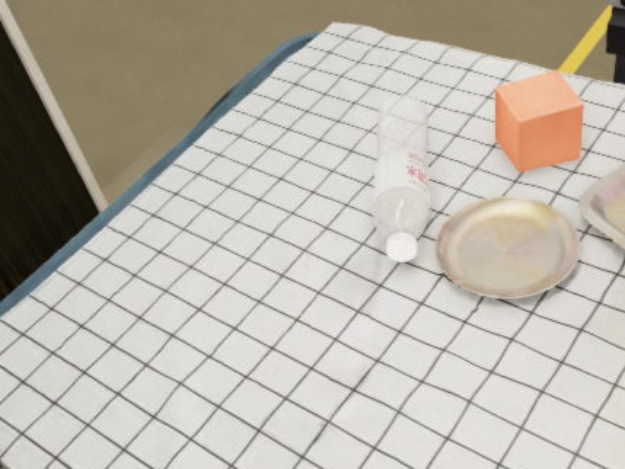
Of point (12, 115) and the clear water bottle near (410, 191), which lies nearer to the camera?
Looks like the clear water bottle near (410, 191).
Give the depth of the round plate near (500, 258) relative to the camera. I need it in centimetres.
Looks like 78.0 centimetres.
If I drew a straight line from the round plate near (500, 258) to the clear water bottle near (410, 191), how long would it be (centimetres)?
About 10.9 centimetres, straight-line.
For this image, determine the depth of the orange red cube near (528, 140). I need it in centimetres.
Around 83.1 centimetres.
